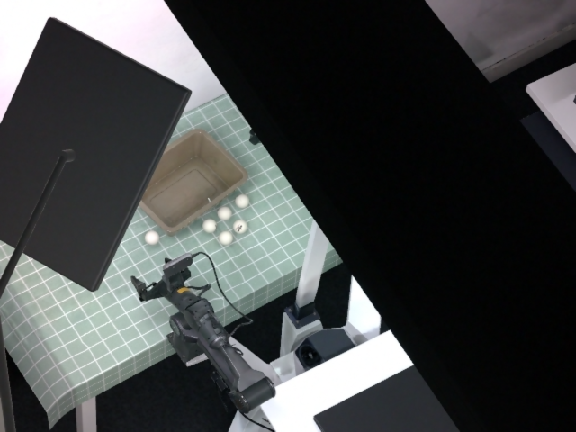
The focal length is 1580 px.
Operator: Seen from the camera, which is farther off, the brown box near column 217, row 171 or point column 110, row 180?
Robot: the brown box near column 217, row 171
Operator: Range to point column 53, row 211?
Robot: 3.23 metres
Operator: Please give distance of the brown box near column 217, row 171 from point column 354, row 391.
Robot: 0.81 metres
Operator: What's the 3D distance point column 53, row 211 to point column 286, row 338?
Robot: 1.25 metres
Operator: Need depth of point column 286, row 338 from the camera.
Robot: 4.33 metres
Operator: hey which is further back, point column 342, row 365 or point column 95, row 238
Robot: point column 342, row 365
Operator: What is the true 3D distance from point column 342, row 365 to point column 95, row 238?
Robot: 1.15 metres
